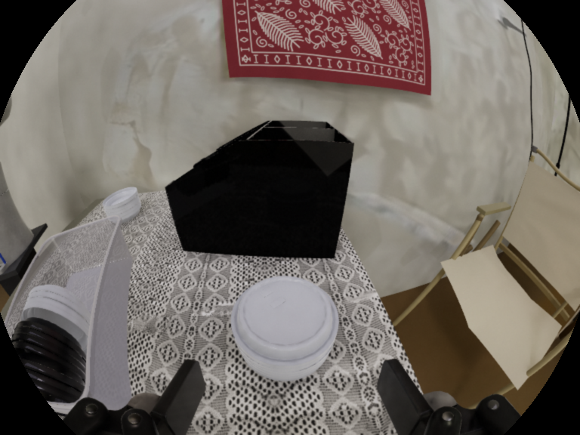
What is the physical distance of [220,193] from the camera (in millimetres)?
217

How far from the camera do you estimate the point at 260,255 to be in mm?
262

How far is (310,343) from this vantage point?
0.383ft

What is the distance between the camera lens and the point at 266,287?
159 millimetres

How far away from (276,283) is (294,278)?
1.5 centimetres

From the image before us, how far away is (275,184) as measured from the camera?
0.210 m

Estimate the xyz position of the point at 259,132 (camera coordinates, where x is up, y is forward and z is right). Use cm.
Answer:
(10.4, 24.1, -3.7)

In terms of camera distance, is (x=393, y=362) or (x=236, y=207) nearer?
(x=393, y=362)

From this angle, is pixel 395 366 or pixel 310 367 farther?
pixel 310 367

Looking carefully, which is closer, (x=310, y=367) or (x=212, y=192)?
(x=310, y=367)

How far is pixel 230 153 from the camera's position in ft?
0.636

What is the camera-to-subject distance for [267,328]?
127 millimetres

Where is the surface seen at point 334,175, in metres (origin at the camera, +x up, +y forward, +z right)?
(0.042, 0.203, 0.044)

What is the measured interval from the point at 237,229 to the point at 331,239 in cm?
11.2

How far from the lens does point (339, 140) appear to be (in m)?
0.243

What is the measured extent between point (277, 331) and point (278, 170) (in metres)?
0.144

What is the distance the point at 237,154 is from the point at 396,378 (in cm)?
20.8
